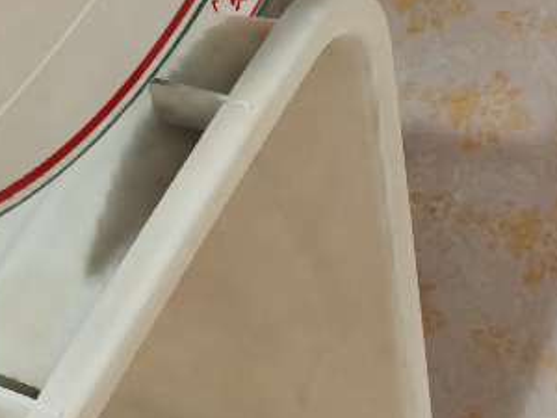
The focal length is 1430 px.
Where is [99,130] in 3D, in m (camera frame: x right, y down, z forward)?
(-0.038, -0.016, 0.299)

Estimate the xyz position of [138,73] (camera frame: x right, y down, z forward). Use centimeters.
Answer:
(-3.0, -2.9, 30.5)

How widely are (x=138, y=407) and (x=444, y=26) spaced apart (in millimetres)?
369

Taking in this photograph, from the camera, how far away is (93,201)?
33.9 cm

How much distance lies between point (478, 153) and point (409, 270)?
0.366 metres

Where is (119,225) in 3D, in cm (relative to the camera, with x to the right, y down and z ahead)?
(-3.7, 0.4, 33.2)

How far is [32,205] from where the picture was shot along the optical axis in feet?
1.135

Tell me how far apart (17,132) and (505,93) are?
0.606 m

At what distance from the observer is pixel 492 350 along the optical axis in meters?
0.764

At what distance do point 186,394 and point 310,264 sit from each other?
139 millimetres

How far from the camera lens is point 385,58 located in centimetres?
40.2

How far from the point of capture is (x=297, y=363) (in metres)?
0.541

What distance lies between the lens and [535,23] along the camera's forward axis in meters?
0.881

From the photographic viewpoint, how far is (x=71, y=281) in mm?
324

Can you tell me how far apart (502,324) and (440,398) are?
5.4 cm

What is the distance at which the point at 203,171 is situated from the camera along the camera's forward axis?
321mm

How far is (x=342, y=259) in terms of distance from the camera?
478 millimetres
